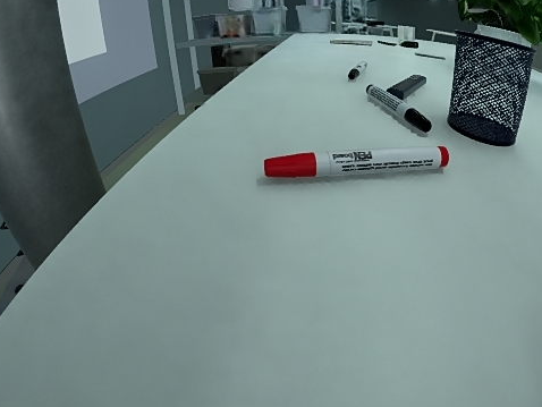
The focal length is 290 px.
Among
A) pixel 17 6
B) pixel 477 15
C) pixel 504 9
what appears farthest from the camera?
pixel 477 15

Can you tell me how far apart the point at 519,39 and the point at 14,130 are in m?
0.923

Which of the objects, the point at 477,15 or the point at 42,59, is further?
the point at 477,15

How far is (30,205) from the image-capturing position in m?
0.246

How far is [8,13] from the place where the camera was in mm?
150

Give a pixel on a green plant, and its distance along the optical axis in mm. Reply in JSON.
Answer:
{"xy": [489, 3], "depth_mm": 382}

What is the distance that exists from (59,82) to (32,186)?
0.383 ft

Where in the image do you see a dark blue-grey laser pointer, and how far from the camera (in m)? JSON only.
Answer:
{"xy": [403, 92], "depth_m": 0.323}

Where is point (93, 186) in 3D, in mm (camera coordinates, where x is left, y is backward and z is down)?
(220, -319, -18)

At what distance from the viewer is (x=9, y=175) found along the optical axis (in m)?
0.219

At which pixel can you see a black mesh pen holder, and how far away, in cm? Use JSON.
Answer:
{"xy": [472, 135], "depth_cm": 23.2}

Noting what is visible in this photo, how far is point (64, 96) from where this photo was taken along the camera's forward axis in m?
0.249

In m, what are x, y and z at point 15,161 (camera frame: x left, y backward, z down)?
(0.260, -0.217, -0.038)

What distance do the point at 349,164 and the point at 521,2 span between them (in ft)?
2.192

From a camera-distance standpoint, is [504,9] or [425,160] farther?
[504,9]

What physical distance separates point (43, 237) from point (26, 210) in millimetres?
41

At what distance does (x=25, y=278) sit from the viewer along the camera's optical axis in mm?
488

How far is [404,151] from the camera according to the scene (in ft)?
0.600

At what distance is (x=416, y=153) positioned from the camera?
0.182 m

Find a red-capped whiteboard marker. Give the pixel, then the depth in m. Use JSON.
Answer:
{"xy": [354, 166], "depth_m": 0.182}

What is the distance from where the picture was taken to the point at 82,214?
0.301 metres
